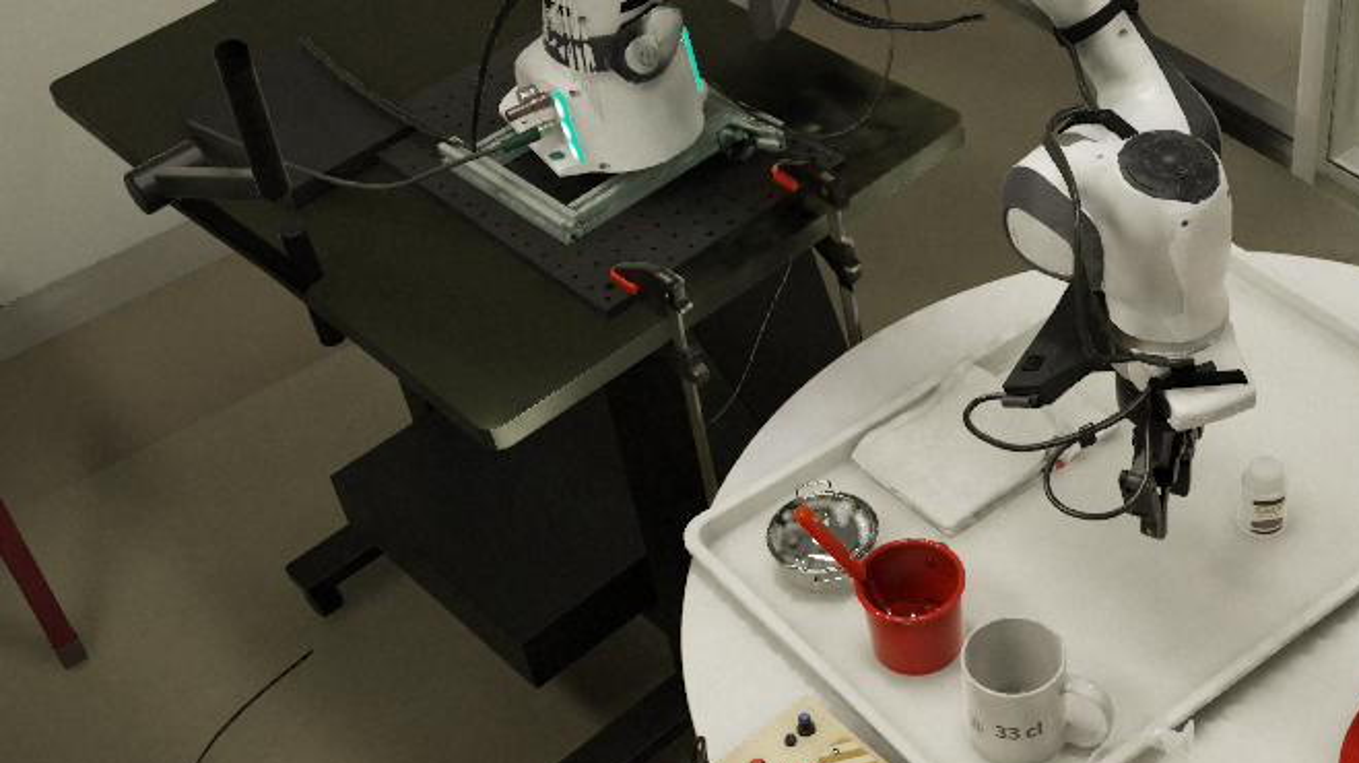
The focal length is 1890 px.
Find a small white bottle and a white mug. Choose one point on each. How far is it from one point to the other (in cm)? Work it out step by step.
Small white bottle: pixel (1258, 495), depth ≈ 160.8 cm
White mug: pixel (1019, 712), depth ≈ 144.4 cm
Offset across the image ≈ 27.5 cm
Depth offset = 160.8 - 144.4 = 16.4 cm
Straight-line distance = sqrt(offset across the image^2 + depth offset^2) = sqrt(27.5^2 + 16.4^2) = 32.0 cm
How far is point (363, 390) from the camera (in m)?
3.089
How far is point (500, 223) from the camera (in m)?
1.859
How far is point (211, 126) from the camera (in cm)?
202.9
